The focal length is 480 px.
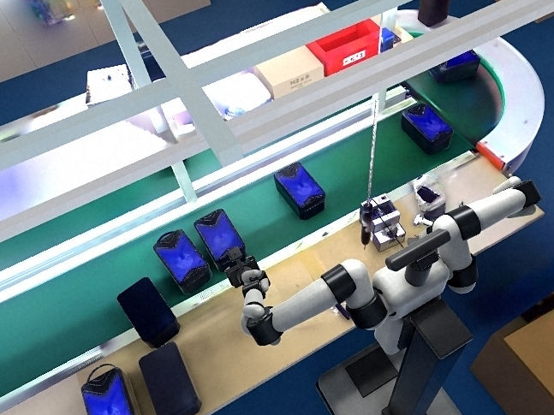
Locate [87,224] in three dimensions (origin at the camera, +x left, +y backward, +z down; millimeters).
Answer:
(850, -2200, 74)

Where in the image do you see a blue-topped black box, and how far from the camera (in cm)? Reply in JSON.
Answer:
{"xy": [181, 269], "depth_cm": 189.8}

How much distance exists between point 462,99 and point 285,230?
1.169m

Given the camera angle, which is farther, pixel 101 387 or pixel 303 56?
pixel 303 56

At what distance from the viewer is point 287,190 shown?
206.5 cm

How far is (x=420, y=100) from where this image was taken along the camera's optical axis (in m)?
2.438

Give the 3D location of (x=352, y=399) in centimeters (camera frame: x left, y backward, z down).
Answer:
(-33.6, -219.5, 84.8)

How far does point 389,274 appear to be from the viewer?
1.306 m

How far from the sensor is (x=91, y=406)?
164.2 centimetres

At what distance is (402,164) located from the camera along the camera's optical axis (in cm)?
221.4

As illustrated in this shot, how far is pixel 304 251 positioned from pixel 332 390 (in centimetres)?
69.2

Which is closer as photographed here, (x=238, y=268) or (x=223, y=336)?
(x=238, y=268)

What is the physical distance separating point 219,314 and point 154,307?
0.245 meters

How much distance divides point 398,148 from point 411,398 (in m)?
1.110

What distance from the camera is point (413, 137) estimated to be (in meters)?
2.267

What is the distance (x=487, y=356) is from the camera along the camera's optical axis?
2.167 metres

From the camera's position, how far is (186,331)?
1.865 meters

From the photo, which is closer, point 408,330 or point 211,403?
point 408,330
